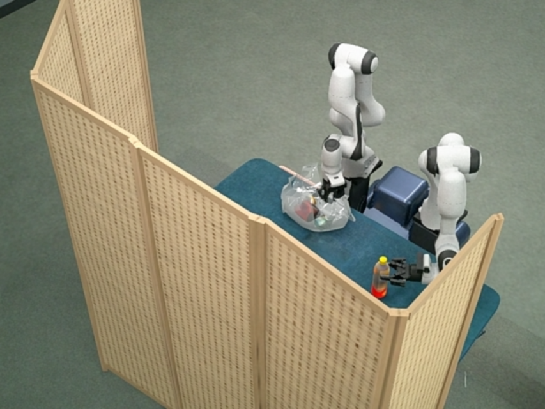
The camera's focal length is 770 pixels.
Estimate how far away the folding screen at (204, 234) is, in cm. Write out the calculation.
Physical size ≈ 164.3 cm
Endpoints: (47, 142), (452, 380)
Apparent size = √((452 − 47)² + (380 − 142)²) = 470 px
Distance from the camera = focal length × physical size / apparent size = 770 × 164.3 / 470 = 269.2 cm
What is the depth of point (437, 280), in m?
2.041
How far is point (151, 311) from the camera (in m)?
3.035
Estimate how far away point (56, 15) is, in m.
2.811
